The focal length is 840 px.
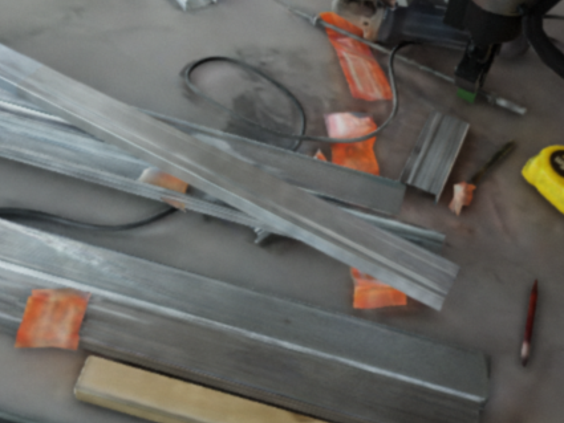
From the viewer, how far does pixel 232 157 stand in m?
0.88

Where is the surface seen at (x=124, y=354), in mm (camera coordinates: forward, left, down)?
(786, 144, 128)

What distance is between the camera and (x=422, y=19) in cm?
106.3

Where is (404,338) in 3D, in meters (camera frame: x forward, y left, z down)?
(0.816, -0.115, 0.118)

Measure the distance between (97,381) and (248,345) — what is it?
138 millimetres

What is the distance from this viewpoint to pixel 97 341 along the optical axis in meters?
0.78

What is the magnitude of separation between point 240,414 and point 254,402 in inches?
0.62

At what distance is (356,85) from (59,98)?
359 millimetres

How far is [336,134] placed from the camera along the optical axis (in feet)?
3.20

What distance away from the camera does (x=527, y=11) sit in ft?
2.84

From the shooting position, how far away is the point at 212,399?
29.81 inches

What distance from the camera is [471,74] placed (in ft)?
3.11

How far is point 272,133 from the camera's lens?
3.185 feet

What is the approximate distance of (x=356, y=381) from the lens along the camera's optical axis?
786 millimetres

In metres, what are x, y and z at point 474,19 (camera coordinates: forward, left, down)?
(0.918, -0.215, -0.215)

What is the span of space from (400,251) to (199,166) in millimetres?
221
